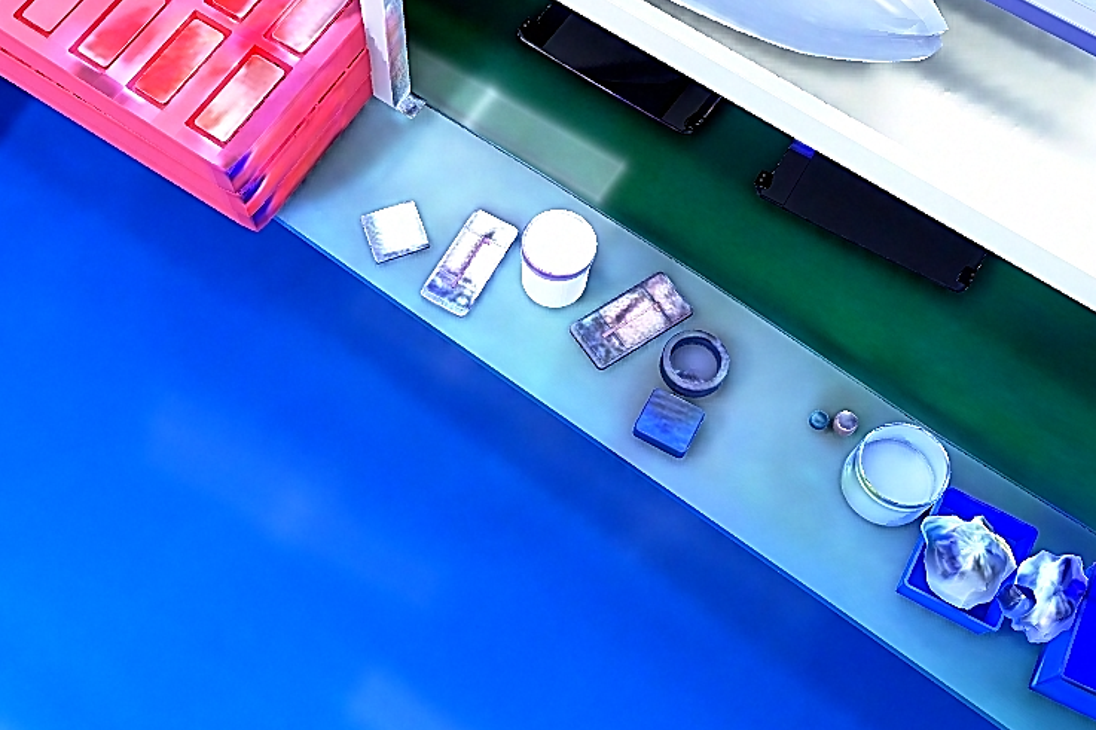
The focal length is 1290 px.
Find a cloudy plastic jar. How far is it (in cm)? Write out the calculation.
Pixel: (891, 477)
Endpoints: (856, 512), (933, 435)
Size in pixels = √((933 − 856)² + (512 − 435)²) = 109 px
True size ≈ 14.8 cm
Depth = focal length × true size / size in pixels = 1290 × 14.8 / 109 = 175.2 cm
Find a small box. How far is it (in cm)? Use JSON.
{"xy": [677, 421], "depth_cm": 184.8}
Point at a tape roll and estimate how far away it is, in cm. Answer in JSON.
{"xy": [695, 369], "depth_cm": 190.0}
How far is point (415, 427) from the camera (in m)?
2.748
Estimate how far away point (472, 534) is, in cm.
264.4
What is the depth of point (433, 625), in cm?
257.7
